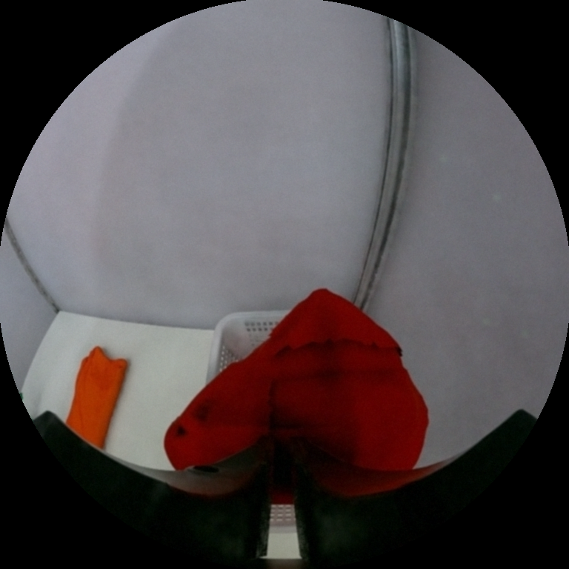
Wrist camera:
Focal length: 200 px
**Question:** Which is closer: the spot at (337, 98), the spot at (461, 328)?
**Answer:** spot at (461, 328)

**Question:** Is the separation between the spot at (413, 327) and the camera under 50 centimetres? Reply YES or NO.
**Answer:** YES.

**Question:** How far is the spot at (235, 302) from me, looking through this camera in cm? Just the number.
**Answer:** 39.7

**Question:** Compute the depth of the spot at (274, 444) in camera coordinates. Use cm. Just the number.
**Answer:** 7.3

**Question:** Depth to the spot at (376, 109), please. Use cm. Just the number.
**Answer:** 15.6

